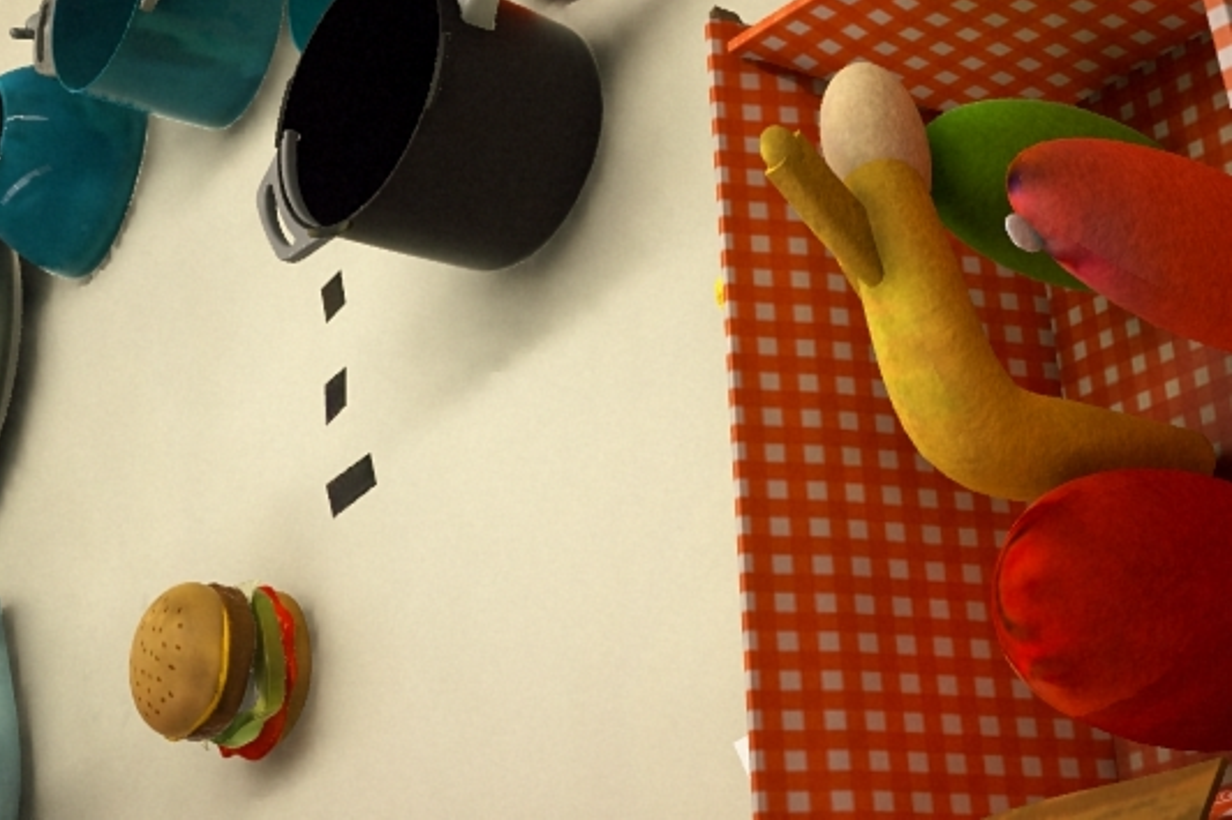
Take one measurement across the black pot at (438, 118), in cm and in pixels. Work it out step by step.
Actual size ≈ 11.9 cm
Endpoints: (310, 37), (591, 51)
Size in pixels = √((591 − 310)² + (51 − 37)²) = 281 px
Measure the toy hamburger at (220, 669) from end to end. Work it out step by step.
Actual size ≈ 7.7 cm
Endpoints: (130, 669), (311, 669)
Size in pixels = 311 − 130 = 181 px
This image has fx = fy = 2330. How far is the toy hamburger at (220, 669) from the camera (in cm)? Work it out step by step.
Distance from the camera = focal length × actual size ÷ size in pixels = 2330 × 7.7 ÷ 181 = 99.1 cm
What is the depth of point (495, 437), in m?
0.92
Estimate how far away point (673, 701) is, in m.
0.79
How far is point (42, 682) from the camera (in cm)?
123.5
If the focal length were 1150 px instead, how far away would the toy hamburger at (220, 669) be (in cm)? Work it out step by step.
Distance from the camera = focal length × actual size ÷ size in pixels = 1150 × 7.7 ÷ 181 = 48.9 cm
